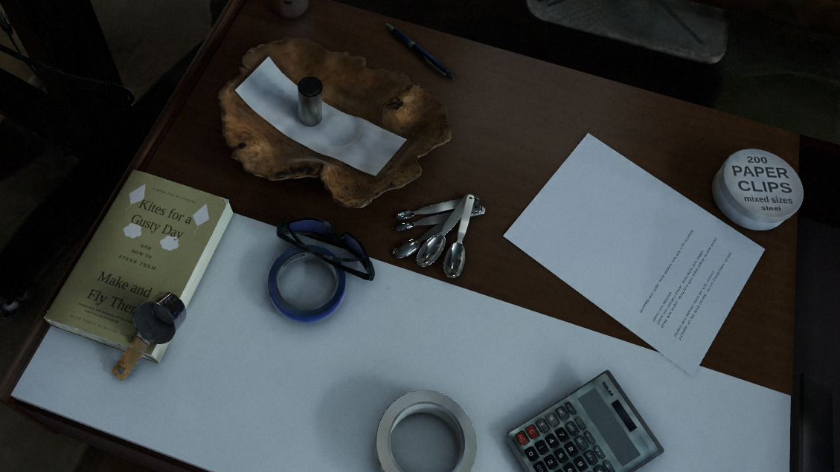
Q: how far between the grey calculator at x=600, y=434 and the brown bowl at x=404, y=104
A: 48.1 centimetres
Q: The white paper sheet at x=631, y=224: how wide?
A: 27.8 centimetres
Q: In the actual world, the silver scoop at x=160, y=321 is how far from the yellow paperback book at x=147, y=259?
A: 8.2 centimetres
